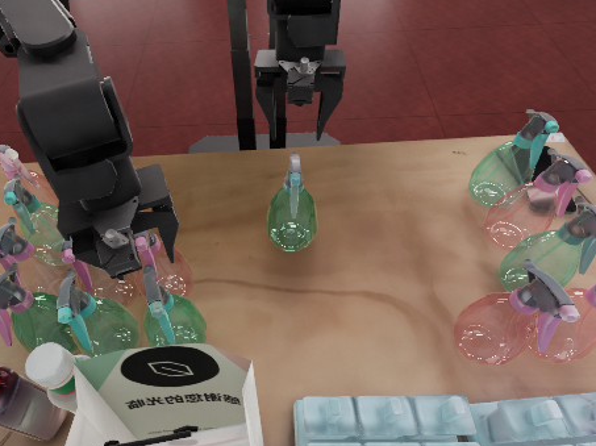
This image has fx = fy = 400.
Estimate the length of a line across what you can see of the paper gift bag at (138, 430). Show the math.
Physical size ≈ 19.2 cm
Edges: (69, 432), (261, 427)
Size in pixels = √((261 − 69)² + (432 − 427)²) = 192 px
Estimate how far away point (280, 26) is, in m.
0.431
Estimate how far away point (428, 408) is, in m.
0.461
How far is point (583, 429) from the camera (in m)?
0.440
